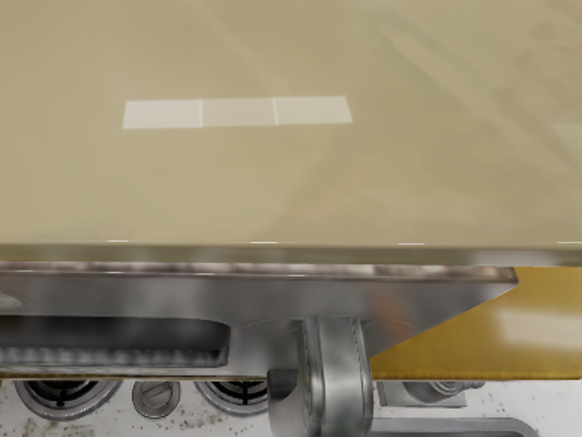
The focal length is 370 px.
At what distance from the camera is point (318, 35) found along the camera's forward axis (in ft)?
0.31

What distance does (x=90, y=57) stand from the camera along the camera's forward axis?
0.08 m

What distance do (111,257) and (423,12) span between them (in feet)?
0.34

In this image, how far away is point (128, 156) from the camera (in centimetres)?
6.7

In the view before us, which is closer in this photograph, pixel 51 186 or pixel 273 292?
pixel 51 186

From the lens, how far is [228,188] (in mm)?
67

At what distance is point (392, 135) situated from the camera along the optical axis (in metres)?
0.08

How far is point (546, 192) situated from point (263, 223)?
0.178 ft

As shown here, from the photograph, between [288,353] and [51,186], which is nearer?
[51,186]

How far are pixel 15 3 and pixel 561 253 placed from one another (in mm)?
137

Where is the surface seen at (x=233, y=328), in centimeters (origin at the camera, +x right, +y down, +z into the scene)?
(-1.9, 3.2, 11.1)

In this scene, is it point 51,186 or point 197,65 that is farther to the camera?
point 197,65

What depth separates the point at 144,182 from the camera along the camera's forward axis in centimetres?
6.5

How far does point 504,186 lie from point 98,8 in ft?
0.34

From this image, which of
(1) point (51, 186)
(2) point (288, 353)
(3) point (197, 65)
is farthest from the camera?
(2) point (288, 353)

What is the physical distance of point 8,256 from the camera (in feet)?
0.19

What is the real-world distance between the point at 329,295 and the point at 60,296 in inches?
2.43

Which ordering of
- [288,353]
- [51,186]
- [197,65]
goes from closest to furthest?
[51,186] < [197,65] < [288,353]

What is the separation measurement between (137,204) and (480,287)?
7.3 centimetres

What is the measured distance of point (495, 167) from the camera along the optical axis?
80mm

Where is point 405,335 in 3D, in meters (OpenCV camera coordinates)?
(0.034, 0.036, 0.127)

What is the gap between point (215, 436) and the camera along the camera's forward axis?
16.05 inches

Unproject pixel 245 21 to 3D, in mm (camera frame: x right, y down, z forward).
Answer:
(-13, -52, 93)
